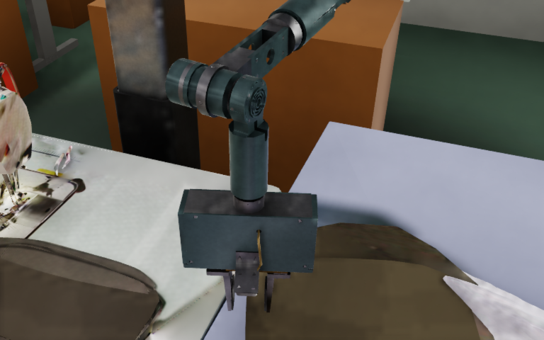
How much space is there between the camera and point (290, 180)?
2.120 metres

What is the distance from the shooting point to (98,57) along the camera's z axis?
209.2 cm

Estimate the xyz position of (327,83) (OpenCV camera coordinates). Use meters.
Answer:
(0.184, -0.284, 1.847)

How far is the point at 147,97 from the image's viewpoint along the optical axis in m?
1.195

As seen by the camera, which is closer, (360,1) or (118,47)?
(118,47)

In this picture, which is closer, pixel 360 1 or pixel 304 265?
pixel 304 265

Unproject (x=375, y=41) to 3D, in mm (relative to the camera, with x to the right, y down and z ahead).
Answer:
(328, -406, 1766)

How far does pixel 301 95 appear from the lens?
190.2 centimetres

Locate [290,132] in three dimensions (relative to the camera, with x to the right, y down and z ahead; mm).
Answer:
(67, -135, 1999)

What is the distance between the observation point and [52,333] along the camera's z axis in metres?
0.739

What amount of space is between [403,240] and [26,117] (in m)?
0.616

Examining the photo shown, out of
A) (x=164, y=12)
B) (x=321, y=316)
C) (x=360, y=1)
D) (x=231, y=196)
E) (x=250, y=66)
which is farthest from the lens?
(x=360, y=1)

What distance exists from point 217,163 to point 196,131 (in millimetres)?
850

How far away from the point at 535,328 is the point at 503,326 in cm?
3.7

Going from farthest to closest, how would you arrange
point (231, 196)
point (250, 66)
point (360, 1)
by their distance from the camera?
point (360, 1), point (231, 196), point (250, 66)

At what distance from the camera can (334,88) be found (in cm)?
184.8

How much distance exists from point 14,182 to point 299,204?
56.5 cm

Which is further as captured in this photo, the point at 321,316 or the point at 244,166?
the point at 321,316

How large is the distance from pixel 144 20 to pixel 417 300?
2.402 ft

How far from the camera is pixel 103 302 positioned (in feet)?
2.573

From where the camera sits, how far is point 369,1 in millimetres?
2073

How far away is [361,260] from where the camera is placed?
31.46 inches

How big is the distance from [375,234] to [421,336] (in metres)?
0.192
